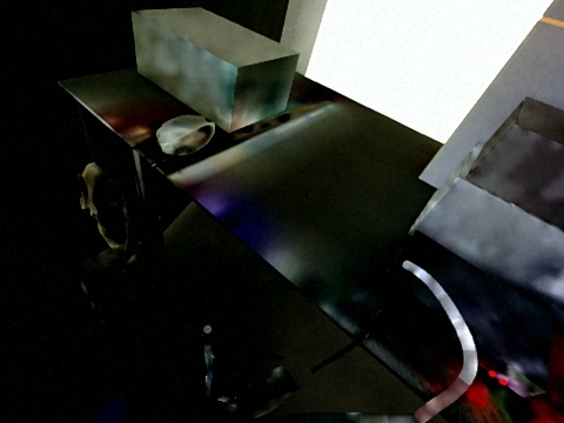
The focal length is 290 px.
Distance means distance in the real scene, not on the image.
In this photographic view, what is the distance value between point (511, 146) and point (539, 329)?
0.27 m

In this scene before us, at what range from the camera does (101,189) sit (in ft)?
2.19

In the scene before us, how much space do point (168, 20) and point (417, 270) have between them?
80.8cm

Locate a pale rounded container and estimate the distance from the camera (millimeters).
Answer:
(179, 134), 589 millimeters

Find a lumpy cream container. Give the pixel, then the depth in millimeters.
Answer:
[106,208], 687 millimeters

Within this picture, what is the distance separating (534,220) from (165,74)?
2.738 ft

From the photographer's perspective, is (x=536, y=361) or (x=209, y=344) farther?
(x=536, y=361)

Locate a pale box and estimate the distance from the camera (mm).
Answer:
[195,56], 650 mm

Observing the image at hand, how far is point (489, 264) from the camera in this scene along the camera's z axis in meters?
0.54

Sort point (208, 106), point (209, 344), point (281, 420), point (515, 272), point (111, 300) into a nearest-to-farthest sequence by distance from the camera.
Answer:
point (209, 344), point (281, 420), point (515, 272), point (208, 106), point (111, 300)

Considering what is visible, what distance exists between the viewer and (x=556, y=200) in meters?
0.45

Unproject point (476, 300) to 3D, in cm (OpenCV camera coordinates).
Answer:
(29.3, 13.6, 48.0)

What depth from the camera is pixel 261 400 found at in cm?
69.5

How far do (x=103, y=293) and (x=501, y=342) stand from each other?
0.96m

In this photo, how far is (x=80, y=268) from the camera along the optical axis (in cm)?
80.0

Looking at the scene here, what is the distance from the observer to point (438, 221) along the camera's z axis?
557 mm

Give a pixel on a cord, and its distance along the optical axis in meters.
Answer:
(442, 297), 0.417 meters

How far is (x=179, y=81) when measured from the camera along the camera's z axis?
2.376 feet

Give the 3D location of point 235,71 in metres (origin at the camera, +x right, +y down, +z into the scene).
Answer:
(-0.104, -0.299, 0.602)

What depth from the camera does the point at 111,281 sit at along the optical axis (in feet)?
2.79

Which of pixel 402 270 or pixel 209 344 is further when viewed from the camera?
pixel 402 270
